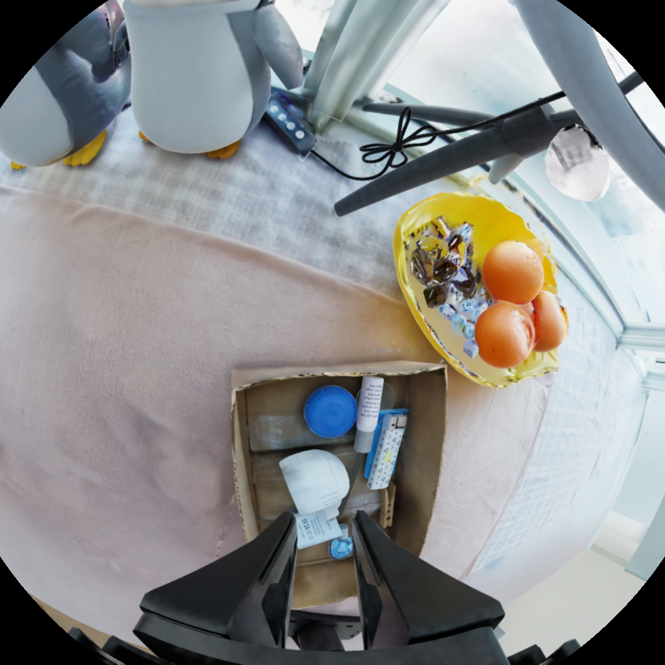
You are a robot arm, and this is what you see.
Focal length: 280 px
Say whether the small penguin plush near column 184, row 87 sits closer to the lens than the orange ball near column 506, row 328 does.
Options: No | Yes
Yes
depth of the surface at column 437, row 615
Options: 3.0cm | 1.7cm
3.0cm
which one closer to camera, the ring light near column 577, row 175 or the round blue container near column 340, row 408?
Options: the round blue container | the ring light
the ring light
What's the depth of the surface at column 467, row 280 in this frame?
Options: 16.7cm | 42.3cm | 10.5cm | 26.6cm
26.6cm
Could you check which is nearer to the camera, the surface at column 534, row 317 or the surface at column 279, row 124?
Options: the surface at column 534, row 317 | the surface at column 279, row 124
the surface at column 279, row 124
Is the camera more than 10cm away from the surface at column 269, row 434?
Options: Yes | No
Yes
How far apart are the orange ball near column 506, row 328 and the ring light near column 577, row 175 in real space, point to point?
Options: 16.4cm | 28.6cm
16.4cm
